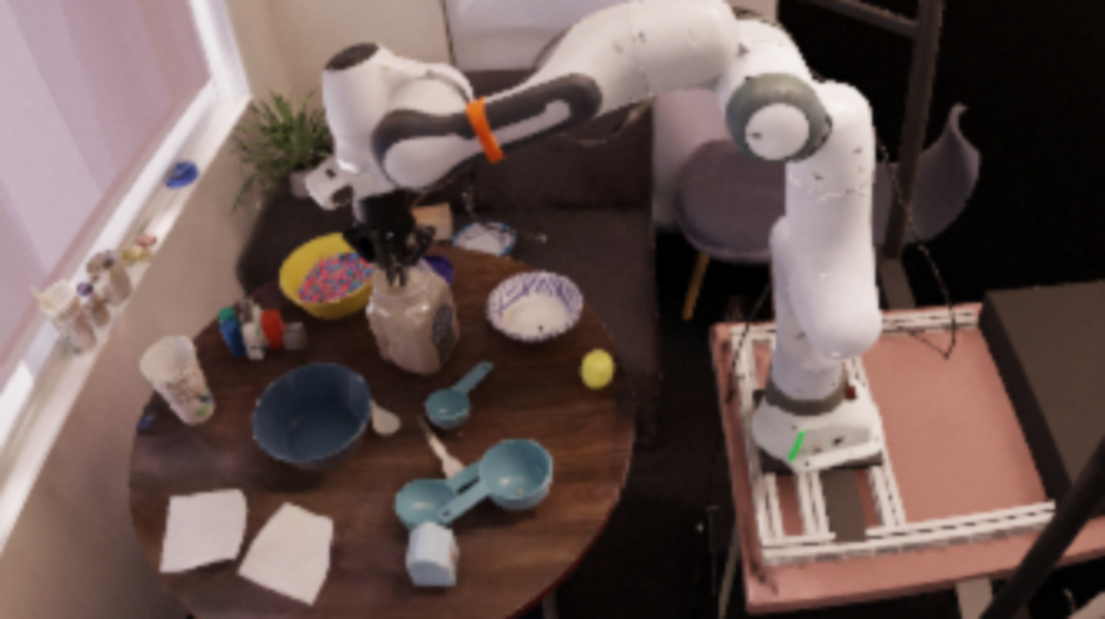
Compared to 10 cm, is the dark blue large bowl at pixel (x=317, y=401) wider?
yes

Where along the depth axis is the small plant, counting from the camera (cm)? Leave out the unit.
234.6

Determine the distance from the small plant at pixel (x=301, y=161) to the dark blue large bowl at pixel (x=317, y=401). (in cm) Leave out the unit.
130.3

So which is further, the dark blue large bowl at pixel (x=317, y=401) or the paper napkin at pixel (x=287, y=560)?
dark blue large bowl

